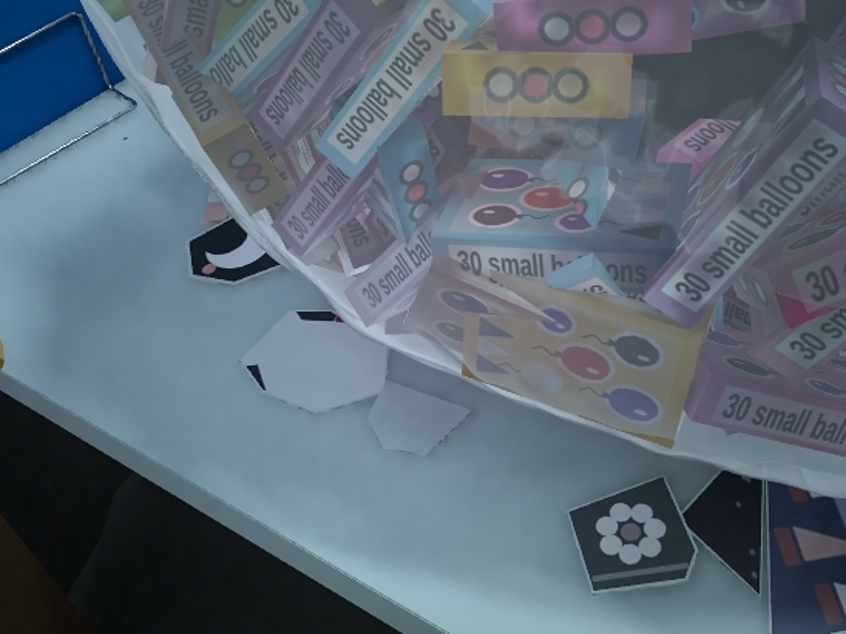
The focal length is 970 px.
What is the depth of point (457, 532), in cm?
45.6
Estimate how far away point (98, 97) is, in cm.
82.2
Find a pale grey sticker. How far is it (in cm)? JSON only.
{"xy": [397, 411], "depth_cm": 51.2}
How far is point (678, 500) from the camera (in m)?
0.450
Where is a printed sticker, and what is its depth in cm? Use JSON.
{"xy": [613, 540], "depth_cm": 43.6}
